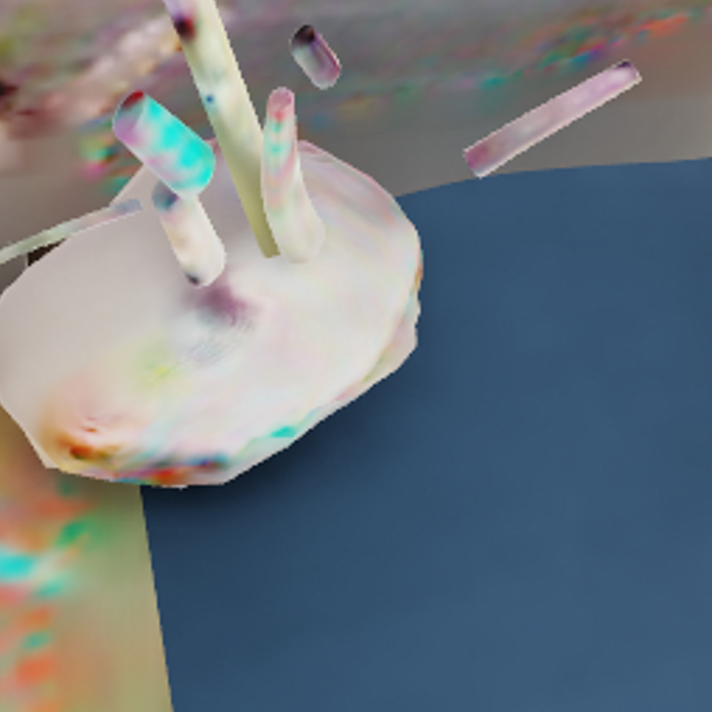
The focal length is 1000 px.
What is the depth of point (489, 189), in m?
0.390
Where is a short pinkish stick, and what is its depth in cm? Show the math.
Position in the image: (511, 138)
Opposite edges: (468, 166), (632, 67)
Apparent span = sqrt((632 - 468)^2 + (166 - 67)^2) = 192 px
Real span ≈ 5.0 cm
Distance from the camera = focal length * real span / apparent span = 1000 * 5.0 / 192 = 26.0 cm
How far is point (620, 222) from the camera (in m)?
0.390
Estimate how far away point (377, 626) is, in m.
0.271
